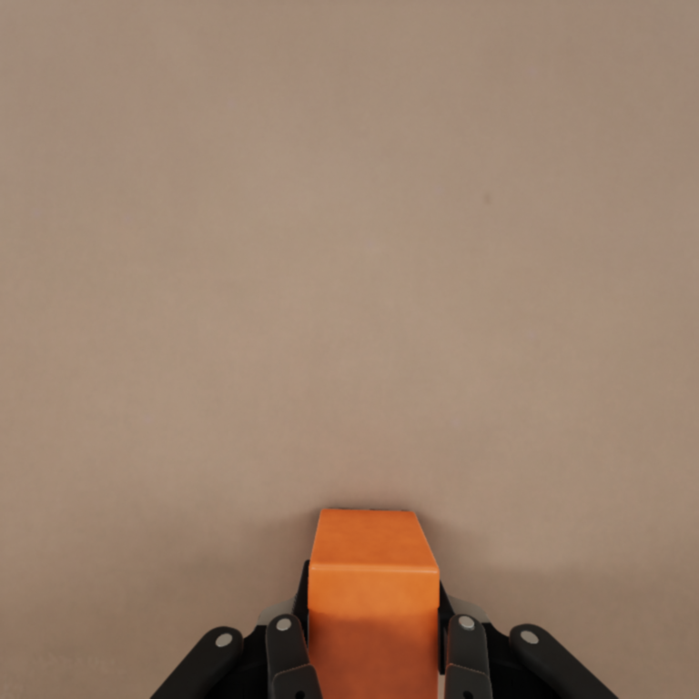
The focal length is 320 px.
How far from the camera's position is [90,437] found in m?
0.177

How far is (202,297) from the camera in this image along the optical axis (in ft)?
0.592

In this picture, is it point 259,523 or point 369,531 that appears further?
point 259,523

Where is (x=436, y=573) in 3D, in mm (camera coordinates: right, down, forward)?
(33, 84, 121)

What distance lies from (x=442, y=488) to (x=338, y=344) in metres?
0.096

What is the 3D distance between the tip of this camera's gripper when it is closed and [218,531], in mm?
82

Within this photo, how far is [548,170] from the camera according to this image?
181 mm

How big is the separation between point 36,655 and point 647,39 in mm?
479

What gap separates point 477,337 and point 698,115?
0.584 ft

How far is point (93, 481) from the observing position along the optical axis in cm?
17.6

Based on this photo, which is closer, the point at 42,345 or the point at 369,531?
the point at 369,531

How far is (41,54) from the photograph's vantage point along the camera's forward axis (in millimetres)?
190

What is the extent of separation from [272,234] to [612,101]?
207 mm

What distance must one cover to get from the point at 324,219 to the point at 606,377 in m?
0.177

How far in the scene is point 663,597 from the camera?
0.550 feet

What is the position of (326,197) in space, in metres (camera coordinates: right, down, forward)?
(-0.013, -0.086, 0.182)

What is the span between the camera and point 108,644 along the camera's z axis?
6.73 inches

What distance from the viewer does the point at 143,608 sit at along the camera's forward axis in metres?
0.172

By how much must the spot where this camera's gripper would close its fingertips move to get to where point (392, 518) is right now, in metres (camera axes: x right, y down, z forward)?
(0.013, -0.026, 0.004)

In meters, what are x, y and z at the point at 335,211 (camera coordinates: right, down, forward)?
(-0.008, -0.078, 0.182)

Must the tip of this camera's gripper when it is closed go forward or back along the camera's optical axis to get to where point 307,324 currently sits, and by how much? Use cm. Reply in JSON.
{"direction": "forward", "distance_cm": 2.2}

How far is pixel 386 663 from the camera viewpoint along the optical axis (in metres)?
0.119

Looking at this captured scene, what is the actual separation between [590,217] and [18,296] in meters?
0.324

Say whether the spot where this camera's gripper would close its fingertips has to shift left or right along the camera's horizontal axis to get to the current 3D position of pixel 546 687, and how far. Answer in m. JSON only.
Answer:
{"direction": "right", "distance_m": 0.051}
